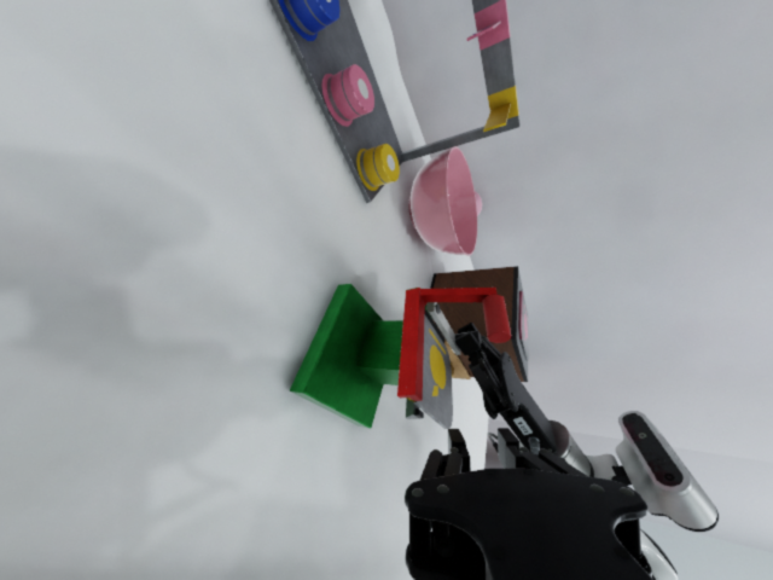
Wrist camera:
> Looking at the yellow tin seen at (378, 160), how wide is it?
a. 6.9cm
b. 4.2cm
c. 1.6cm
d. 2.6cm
b. 4.2cm
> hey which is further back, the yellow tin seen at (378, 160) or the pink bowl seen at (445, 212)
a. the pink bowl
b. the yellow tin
a. the pink bowl
